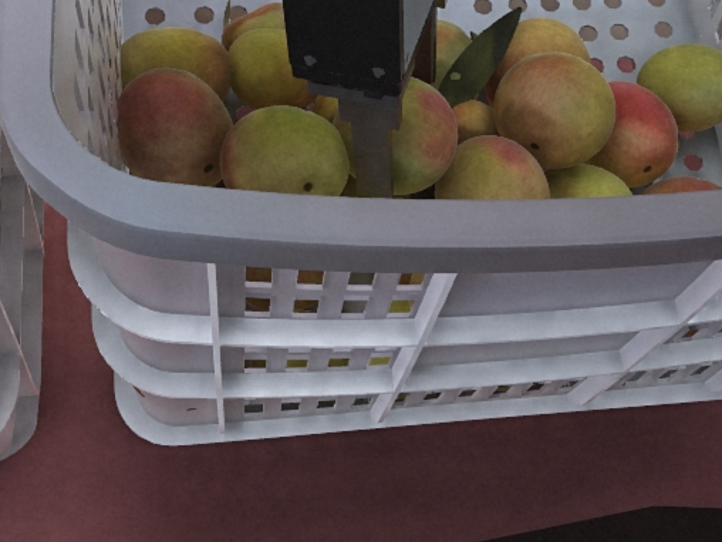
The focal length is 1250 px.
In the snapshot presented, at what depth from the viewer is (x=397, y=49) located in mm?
453

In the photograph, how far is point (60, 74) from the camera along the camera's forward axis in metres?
0.372

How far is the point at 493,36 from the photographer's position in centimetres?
63.8

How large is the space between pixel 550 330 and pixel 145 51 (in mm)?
267

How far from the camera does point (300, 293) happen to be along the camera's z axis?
0.424 metres

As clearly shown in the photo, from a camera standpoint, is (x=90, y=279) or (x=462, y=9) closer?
(x=90, y=279)

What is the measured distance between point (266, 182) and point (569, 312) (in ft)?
0.529

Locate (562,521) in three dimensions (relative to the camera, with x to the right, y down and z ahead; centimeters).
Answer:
(9.1, 11.3, 56.5)

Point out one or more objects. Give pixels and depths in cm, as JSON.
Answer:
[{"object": "peach", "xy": [576, 96], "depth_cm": 58.4}, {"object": "white basket", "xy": [513, 312], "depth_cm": 45.9}, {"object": "leaf", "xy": [493, 51], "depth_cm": 63.7}]

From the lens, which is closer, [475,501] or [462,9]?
[475,501]

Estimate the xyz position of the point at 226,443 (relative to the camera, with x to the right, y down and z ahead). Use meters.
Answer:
(-0.063, 0.081, 0.598)

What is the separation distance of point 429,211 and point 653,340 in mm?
180

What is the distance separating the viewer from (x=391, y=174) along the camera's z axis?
55.3 centimetres

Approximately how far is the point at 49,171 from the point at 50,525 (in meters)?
0.260

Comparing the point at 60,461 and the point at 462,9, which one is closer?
the point at 60,461

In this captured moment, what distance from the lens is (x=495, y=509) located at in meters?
0.569

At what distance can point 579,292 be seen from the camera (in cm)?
44.3

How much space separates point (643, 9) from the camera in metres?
0.718
